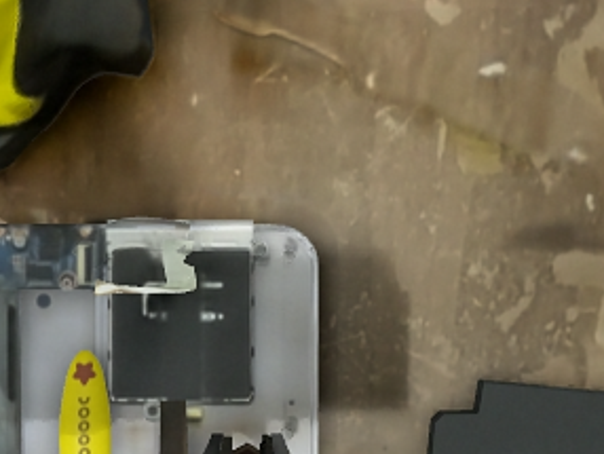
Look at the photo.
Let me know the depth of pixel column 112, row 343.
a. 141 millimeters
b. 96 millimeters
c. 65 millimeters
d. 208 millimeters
d
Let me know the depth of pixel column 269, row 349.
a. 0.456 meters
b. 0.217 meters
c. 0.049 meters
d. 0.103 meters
b
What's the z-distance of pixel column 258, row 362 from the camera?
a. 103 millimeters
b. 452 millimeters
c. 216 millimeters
c
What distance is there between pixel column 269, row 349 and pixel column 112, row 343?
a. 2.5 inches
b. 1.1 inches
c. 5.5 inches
a
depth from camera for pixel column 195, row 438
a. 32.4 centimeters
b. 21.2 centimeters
b
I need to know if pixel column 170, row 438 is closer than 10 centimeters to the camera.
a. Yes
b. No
b
